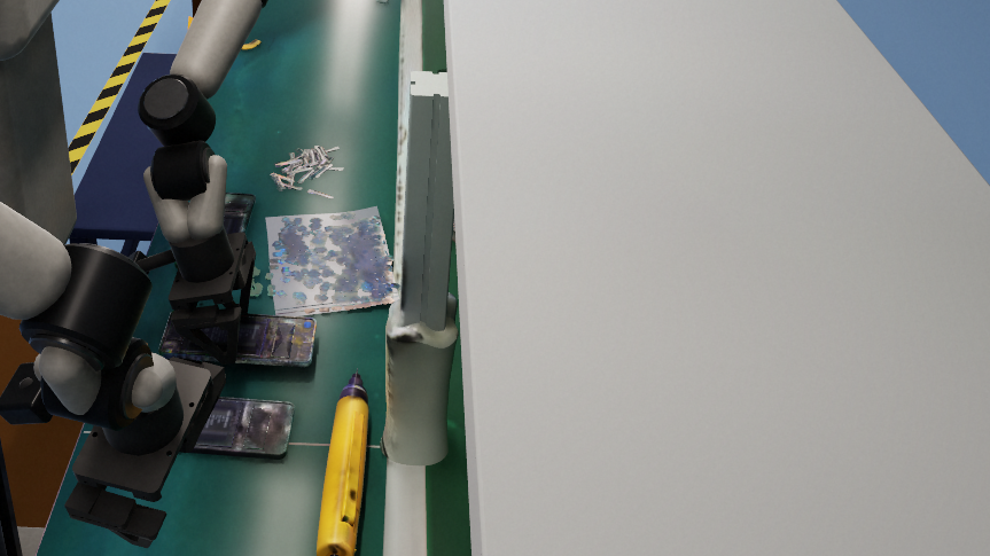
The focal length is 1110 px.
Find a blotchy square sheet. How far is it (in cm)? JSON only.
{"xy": [308, 276], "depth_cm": 132.7}
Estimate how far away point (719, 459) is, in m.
0.52
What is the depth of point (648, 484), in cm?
50.6
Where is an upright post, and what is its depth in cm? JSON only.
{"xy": [427, 260], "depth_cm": 98.7}
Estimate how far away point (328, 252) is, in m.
1.37
